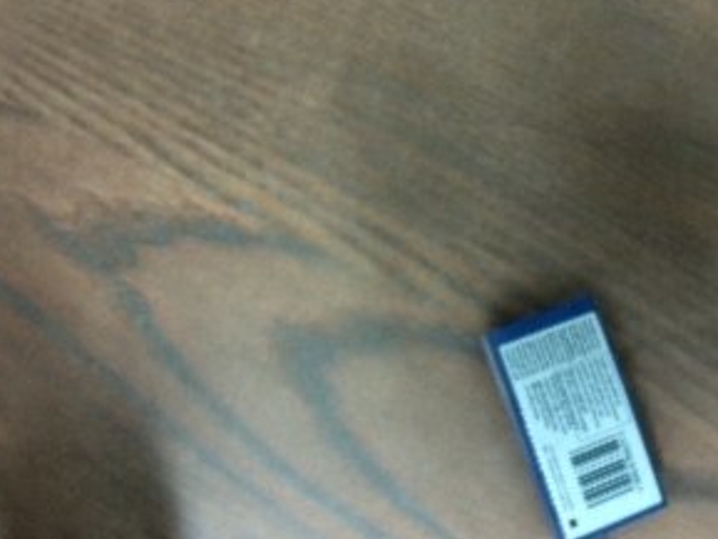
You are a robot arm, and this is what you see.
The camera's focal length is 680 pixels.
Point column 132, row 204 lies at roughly 26.0 centimetres from the camera.
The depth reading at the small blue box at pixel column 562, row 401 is 20.7 centimetres.
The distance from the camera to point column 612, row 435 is 20.3 centimetres.
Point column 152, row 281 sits 25.2 centimetres from the camera.
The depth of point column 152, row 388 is 24.4 centimetres.
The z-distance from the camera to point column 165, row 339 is 24.7 centimetres.
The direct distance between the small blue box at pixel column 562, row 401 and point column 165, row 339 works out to 14.4 centimetres.
